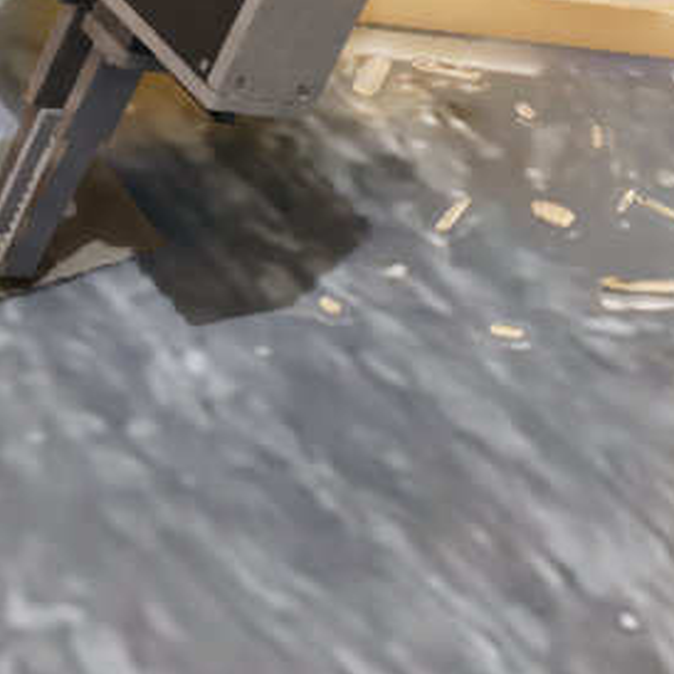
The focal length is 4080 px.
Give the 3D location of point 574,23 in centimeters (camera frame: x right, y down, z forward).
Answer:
(8.8, -11.7, 152.1)

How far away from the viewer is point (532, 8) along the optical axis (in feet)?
4.974

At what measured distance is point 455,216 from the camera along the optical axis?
4.722ft

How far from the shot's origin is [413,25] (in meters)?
1.521

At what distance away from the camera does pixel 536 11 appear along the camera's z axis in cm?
151.7

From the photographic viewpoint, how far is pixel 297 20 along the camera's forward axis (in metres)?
1.262

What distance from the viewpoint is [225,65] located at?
1.258m

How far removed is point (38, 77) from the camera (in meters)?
1.344

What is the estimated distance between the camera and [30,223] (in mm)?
1351

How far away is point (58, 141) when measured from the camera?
1.341 meters
